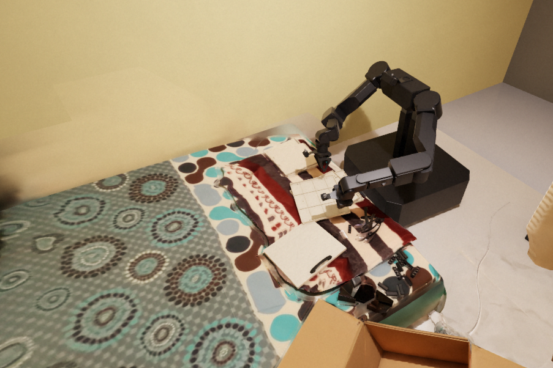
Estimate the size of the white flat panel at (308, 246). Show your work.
Real size ≈ 27.9 cm
Edge pixels: (280, 270), (327, 231)
Apparent size = √((327 - 280)² + (270 - 231)²) = 61 px
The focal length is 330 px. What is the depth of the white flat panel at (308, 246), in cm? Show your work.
Distance from the camera = focal length × real size / apparent size = 330 × 27.9 / 61 = 150.9 cm
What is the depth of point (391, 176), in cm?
136.9
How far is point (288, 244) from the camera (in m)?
1.48
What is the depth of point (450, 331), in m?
1.45
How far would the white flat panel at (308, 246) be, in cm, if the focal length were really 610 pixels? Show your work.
Distance from the camera = focal length × real size / apparent size = 610 × 27.9 / 61 = 279.0 cm
